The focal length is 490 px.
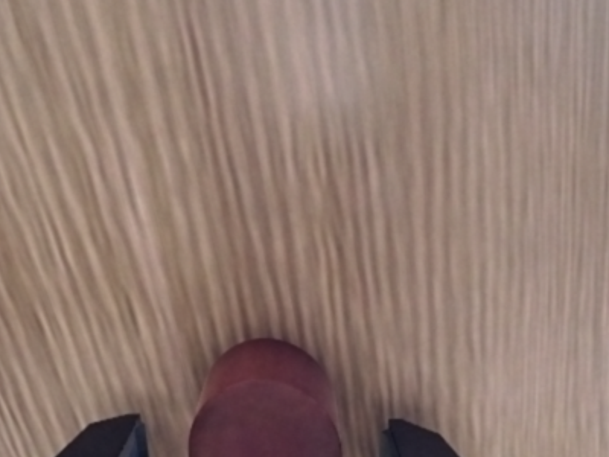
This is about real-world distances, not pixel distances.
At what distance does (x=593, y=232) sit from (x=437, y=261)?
34 millimetres

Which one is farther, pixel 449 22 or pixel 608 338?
pixel 608 338

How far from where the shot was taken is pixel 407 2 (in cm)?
9.3

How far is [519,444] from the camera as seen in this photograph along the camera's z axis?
12.5 centimetres

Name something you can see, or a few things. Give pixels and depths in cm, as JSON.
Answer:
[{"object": "dark red short cylinder", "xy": [277, 422], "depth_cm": 10.2}]

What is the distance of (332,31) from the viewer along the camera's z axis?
0.09 meters

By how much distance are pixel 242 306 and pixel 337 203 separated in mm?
33

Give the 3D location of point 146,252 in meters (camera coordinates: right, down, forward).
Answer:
(-0.035, 0.005, 0.108)

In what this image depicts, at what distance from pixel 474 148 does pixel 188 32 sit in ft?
0.20

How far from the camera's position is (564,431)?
12.4 cm

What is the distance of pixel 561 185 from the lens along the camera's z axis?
104mm

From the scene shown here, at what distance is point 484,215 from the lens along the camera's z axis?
10.6 centimetres

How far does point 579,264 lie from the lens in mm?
110

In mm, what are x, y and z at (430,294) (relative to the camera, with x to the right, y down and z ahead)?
(29, 15, 112)

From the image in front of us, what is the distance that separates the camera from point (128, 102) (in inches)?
3.86

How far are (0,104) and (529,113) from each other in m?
0.11
